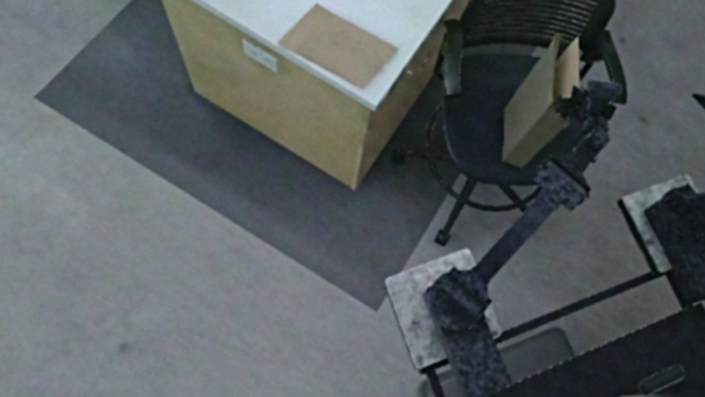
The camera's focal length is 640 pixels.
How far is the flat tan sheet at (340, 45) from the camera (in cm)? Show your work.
Real size ~ 20.4 cm
Edge pixels: (316, 31), (381, 69)
Apparent size = sqrt((381 - 316)**2 + (69 - 31)**2) = 75 px
Depth = focal length * real size / apparent size = 640 * 20.4 / 75 = 174.1 cm
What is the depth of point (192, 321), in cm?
227.2
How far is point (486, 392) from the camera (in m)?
1.288
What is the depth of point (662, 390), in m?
1.449
